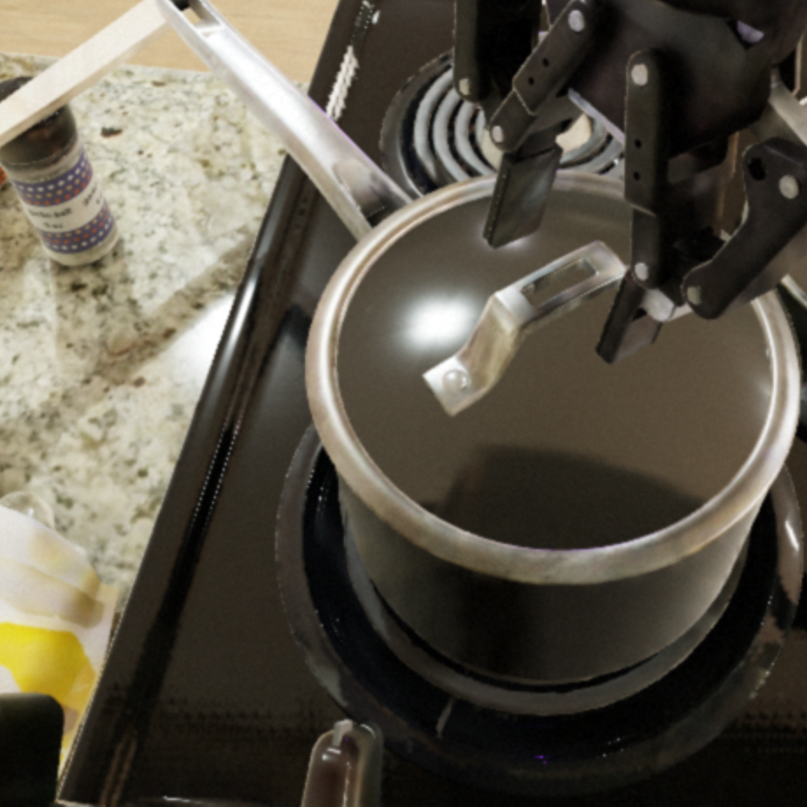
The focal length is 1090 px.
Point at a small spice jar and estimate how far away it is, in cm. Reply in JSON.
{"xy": [72, 234], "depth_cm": 62.2}
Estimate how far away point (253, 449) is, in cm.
51.6
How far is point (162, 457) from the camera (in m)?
0.57
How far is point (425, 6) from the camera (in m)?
0.71
